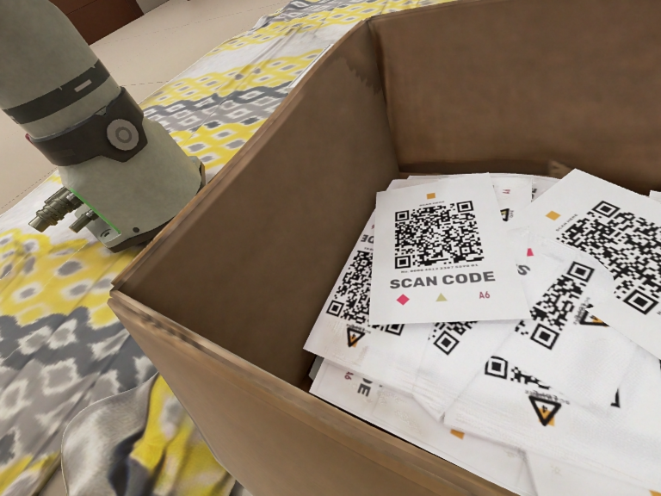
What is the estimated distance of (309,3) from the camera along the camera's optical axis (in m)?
1.111

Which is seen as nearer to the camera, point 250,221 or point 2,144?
point 250,221

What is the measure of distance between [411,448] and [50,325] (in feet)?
1.643

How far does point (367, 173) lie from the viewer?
0.313 m

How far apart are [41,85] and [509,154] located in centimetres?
44.8

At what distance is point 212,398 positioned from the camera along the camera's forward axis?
0.415 feet

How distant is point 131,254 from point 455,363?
0.445 m

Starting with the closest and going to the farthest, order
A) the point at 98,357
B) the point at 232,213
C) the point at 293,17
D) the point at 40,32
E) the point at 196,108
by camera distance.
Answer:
the point at 232,213
the point at 40,32
the point at 98,357
the point at 196,108
the point at 293,17

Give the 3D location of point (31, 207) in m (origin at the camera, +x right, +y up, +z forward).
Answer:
(-0.612, 0.084, 0.667)

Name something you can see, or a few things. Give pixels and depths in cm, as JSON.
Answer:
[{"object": "white qr code card", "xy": [467, 253], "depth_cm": 24.9}]

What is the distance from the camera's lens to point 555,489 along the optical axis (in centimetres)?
16.5

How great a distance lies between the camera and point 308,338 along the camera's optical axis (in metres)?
0.263

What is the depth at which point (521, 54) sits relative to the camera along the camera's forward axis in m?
0.245

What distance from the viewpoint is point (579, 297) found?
0.207m

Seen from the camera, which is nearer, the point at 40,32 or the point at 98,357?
the point at 40,32

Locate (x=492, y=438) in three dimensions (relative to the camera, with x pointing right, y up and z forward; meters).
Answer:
(0.092, -0.108, 0.185)

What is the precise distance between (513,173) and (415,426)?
244 mm

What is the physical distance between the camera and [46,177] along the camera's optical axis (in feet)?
2.515
